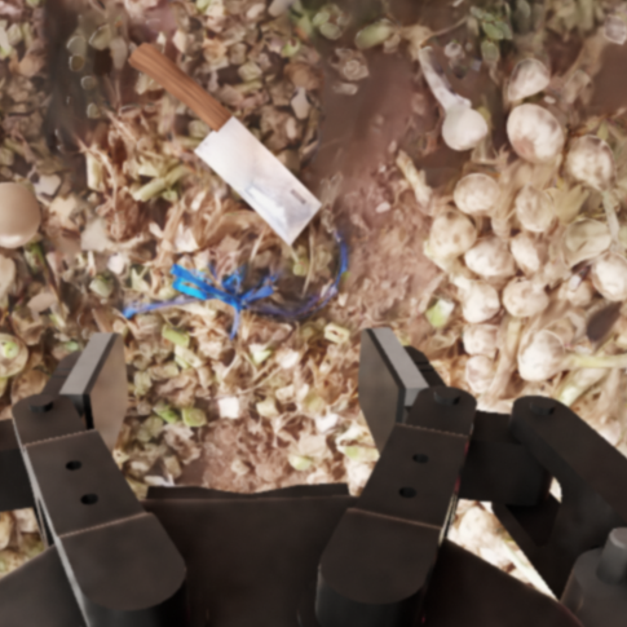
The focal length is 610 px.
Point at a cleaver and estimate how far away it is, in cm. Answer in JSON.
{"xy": [229, 140], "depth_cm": 54.9}
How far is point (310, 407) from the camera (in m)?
0.631
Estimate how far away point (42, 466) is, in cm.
8.5
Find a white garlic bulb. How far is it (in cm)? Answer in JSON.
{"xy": [458, 113], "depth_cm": 53.5}
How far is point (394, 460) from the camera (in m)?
0.085
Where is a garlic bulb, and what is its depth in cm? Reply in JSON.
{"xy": [469, 191], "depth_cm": 53.7}
